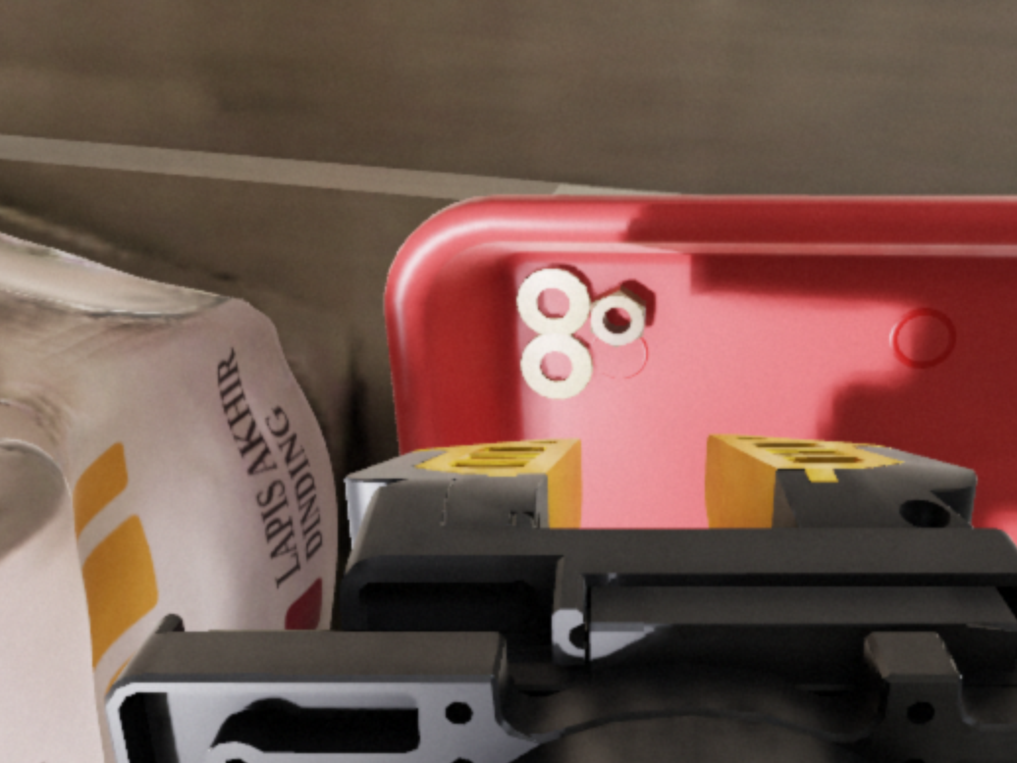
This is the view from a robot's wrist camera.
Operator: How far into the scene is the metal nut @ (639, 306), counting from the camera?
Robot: 0.237m.
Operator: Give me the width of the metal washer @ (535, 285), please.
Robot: 0.019m.
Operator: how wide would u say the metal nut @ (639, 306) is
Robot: 0.014m.
